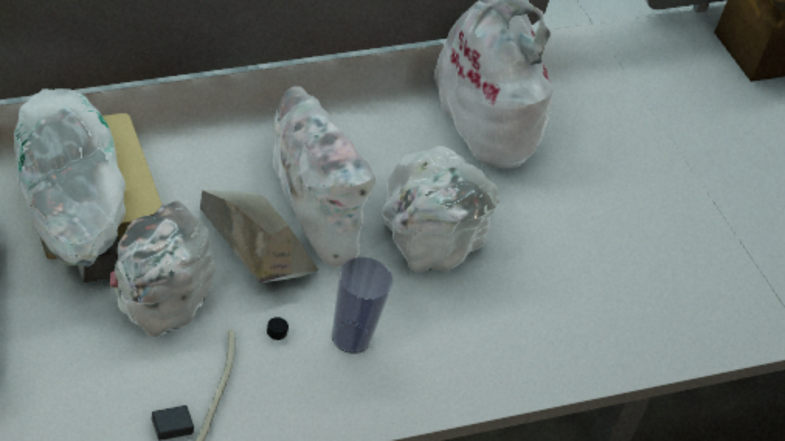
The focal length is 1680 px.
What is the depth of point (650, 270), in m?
2.442
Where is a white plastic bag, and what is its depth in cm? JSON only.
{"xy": [309, 170], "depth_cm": 235.7}
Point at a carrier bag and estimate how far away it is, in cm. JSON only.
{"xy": [509, 69], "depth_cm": 250.3}
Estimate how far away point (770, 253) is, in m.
2.489
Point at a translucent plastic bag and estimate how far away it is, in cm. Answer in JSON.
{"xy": [154, 258], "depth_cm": 221.8}
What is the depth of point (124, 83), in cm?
263.1
